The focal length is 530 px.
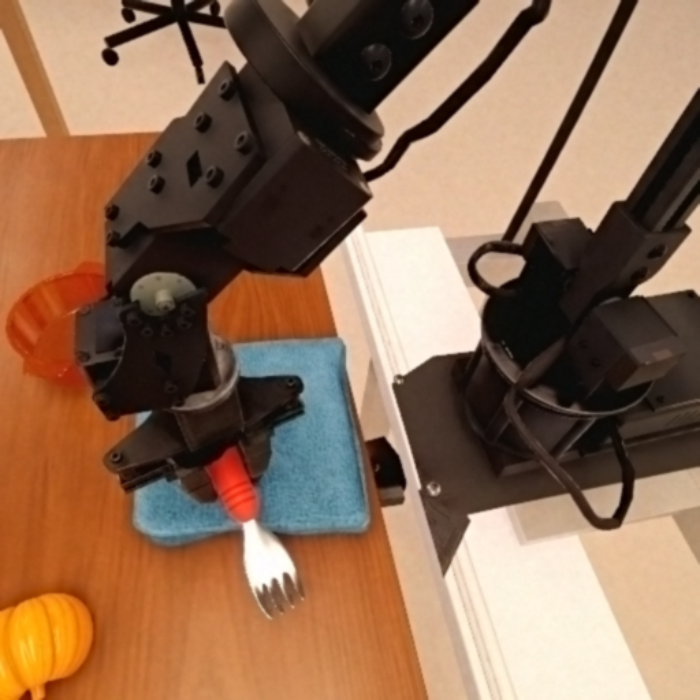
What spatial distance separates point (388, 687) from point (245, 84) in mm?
299

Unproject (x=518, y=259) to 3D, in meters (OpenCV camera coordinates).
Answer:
(0.181, -0.098, 0.567)

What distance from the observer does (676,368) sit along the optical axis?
349mm

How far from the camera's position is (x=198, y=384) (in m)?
0.211

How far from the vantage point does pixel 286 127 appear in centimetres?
11.8

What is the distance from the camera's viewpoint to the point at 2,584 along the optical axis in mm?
305

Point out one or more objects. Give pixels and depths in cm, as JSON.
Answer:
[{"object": "red handled fork", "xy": [260, 554], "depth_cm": 28.6}]

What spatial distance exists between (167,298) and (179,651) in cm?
22.7

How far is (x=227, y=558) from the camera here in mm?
322

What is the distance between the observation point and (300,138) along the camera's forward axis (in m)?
0.116

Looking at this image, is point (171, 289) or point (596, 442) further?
point (596, 442)

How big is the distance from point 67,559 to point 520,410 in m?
0.284

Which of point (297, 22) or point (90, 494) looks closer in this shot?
point (297, 22)

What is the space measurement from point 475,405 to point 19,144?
0.529 metres

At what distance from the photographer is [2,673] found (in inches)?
10.12

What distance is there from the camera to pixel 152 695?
27.9 cm

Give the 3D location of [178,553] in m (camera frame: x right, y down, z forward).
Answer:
(-0.105, 0.124, 0.322)

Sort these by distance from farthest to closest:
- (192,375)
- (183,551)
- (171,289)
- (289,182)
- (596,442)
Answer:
1. (596,442)
2. (183,551)
3. (192,375)
4. (171,289)
5. (289,182)
